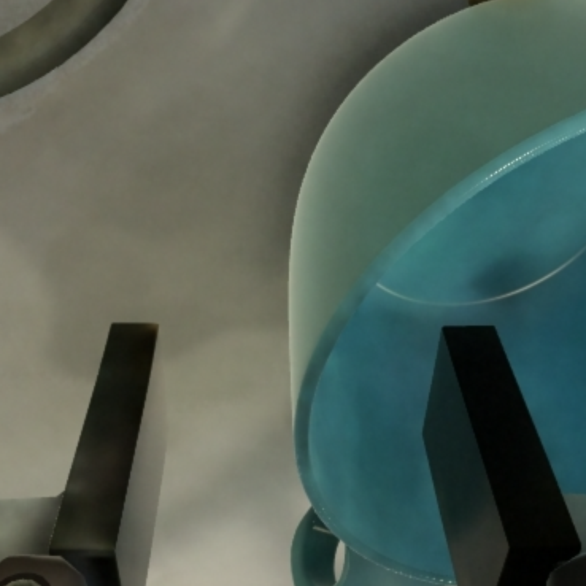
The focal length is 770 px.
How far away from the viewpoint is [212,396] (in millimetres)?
192

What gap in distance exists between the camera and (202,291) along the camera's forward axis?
17.2cm

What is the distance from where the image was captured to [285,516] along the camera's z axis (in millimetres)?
227

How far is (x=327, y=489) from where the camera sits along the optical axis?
12.1cm

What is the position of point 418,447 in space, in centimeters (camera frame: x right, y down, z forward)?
(2.5, 3.1, 15.6)

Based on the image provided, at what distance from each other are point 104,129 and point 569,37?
84mm

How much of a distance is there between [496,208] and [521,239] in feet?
0.04

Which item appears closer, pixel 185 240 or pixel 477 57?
pixel 477 57

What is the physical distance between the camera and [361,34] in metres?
0.14

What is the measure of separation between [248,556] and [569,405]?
0.381 feet

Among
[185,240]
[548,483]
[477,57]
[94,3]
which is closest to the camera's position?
[548,483]

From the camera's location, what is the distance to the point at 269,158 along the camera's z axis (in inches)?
6.08

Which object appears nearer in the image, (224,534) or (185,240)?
(185,240)

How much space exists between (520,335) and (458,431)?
0.09 m

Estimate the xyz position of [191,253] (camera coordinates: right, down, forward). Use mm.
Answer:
(-22, -8, 165)

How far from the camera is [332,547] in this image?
0.15 meters

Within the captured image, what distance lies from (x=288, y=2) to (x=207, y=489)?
0.13m

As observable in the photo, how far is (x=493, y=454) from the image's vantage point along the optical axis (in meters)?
0.09

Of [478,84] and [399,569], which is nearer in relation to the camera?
[478,84]

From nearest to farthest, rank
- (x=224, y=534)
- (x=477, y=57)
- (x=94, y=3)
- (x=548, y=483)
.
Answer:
1. (x=548, y=483)
2. (x=477, y=57)
3. (x=94, y=3)
4. (x=224, y=534)

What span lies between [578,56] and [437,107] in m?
0.02

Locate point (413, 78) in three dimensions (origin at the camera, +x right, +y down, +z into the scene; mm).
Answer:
(17, -31, 113)

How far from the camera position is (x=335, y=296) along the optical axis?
9.6 cm
